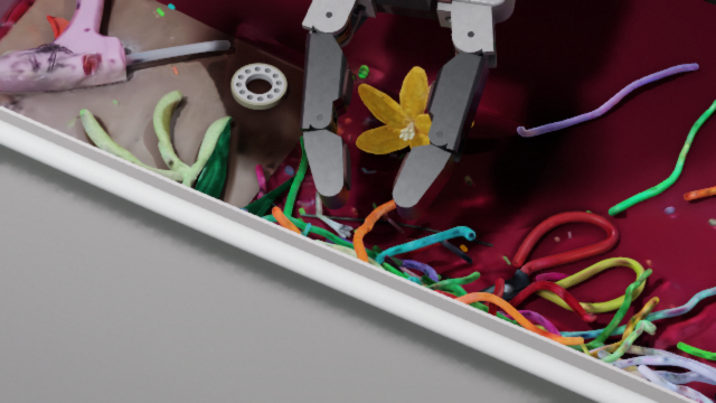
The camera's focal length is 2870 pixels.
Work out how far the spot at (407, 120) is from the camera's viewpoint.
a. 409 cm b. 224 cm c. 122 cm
b
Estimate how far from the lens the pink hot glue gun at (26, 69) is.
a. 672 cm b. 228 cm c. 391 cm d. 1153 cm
b
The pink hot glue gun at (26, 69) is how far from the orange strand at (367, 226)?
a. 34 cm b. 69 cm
a
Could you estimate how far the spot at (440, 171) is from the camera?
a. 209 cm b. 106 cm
a
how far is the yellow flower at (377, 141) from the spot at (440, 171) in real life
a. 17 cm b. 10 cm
a
